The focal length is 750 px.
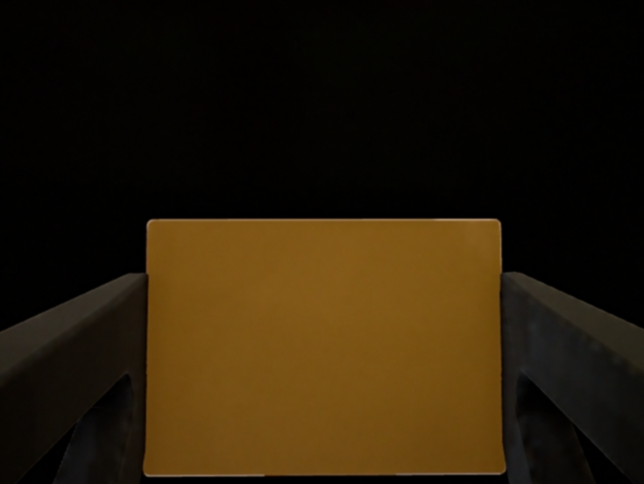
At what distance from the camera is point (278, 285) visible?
0.328 feet

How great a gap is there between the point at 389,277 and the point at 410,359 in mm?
11

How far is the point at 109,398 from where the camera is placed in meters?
0.09

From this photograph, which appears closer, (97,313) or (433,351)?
(97,313)

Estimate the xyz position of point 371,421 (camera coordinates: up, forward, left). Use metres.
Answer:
(-0.024, 0.099, -0.007)

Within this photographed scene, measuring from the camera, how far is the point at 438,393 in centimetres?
9.9

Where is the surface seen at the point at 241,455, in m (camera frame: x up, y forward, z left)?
(-0.028, 0.098, 0.011)

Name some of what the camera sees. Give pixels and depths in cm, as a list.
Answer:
- small flat rectangular block (256, 356): 9.9 cm

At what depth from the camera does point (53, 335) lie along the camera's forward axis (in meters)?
0.07

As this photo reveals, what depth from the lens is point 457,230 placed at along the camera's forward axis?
101 millimetres

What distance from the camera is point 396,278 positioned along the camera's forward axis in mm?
100

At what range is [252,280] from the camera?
0.10 meters

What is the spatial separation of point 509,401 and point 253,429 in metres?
0.03

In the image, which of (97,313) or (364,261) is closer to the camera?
(97,313)

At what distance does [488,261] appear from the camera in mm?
101

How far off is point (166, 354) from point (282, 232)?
22 millimetres

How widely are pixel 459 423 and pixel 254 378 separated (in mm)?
28
